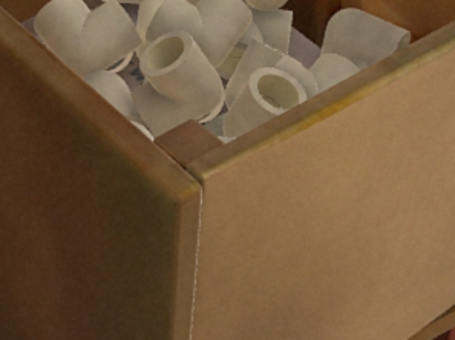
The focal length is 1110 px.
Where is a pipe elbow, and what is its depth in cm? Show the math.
Pixel: (193, 95)
Endpoints: (136, 107), (207, 59)
Apparent size = sqrt((207 - 136)^2 + (107 - 59)^2) = 86 px
Real size: about 4.7 cm
Distance from the camera = focal length * real size / apparent size = 1110 * 4.7 / 86 = 60.7 cm
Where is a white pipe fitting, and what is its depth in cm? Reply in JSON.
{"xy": [106, 29], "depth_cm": 63.6}
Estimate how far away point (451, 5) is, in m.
0.673
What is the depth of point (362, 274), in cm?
60.1
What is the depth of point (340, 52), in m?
0.676
